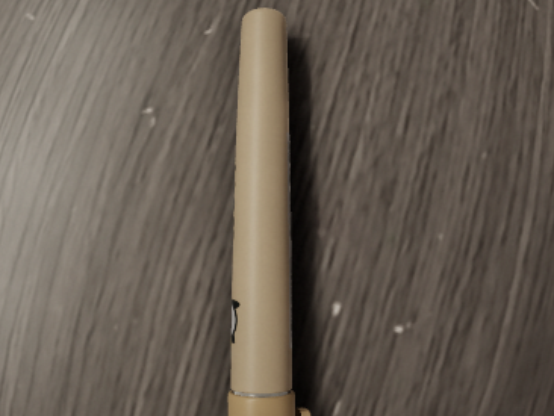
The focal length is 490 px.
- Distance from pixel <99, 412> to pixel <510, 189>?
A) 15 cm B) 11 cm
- B)
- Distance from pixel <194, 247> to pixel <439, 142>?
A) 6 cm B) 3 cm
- A)
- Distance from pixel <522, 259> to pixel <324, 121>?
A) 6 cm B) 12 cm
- A)
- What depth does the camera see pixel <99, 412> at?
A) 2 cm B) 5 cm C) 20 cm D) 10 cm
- D)
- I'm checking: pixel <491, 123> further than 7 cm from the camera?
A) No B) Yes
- B)
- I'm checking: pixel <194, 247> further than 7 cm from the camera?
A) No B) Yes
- B)
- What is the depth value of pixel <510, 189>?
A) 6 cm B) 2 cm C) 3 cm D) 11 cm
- D)
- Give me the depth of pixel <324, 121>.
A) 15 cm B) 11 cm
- B)
